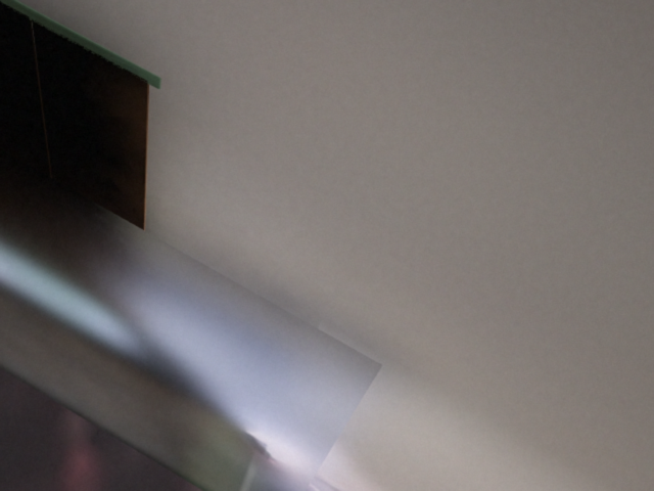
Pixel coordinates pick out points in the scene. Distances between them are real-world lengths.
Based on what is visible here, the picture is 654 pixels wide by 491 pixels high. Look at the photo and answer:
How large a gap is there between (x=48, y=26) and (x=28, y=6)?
50mm

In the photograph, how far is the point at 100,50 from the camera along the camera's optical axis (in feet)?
4.699

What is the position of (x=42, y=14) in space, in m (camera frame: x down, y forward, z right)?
(-0.434, 1.440, -0.536)

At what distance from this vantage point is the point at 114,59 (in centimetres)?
143.2

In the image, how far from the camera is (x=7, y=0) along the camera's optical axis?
145.5 centimetres

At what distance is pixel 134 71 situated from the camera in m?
1.429

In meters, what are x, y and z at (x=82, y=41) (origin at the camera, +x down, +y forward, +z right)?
(-0.384, 1.438, -0.461)

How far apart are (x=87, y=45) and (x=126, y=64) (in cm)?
8.7

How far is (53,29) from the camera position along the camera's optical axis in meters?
1.452

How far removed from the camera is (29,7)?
1.443 meters

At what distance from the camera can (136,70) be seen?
1424mm

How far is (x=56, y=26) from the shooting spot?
4.728ft

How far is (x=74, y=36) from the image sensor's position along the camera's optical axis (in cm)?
143.9

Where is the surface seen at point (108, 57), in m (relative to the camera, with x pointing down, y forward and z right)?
(-0.353, 1.436, -0.410)
